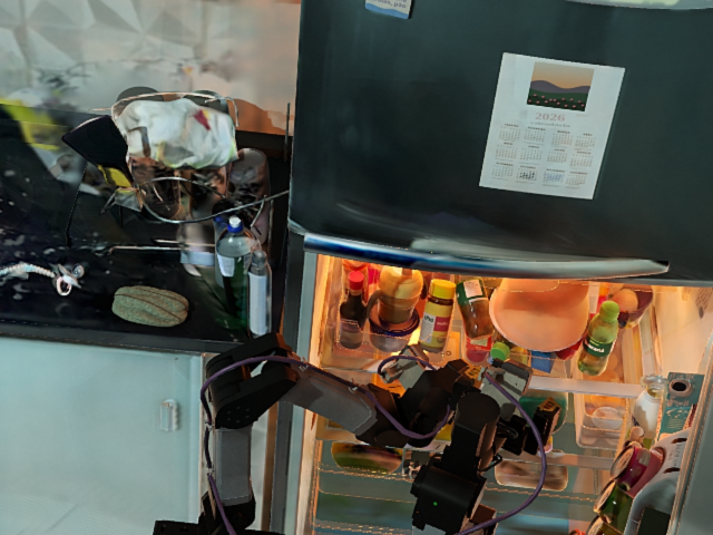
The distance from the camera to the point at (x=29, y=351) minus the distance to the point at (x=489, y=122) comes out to 0.70 m.
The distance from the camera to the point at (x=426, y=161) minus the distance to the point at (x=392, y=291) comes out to -0.51 m.
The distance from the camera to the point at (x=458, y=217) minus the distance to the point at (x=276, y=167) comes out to -0.78 m.
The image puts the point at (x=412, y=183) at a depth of 2.02 m.
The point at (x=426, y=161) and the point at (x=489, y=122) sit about 0.11 m from each other.
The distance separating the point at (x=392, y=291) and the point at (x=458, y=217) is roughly 0.47 m.
